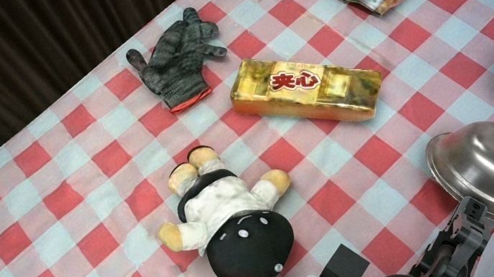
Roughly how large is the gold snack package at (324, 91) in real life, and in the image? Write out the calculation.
Real size ≈ 17.0 cm
Edge pixels: (233, 85), (377, 96)
Size in the image = √((377 − 233)² + (96 − 85)²) = 144 px
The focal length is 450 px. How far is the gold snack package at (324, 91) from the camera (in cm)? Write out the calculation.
Distance = focal length × real size ÷ size in the image = 450 × 17.0 ÷ 144 = 53.1 cm
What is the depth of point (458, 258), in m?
0.34
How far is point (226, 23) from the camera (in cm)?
64.4
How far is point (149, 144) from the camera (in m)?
0.58
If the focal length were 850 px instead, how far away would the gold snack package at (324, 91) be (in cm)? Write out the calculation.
Distance = focal length × real size ÷ size in the image = 850 × 17.0 ÷ 144 = 100.3 cm
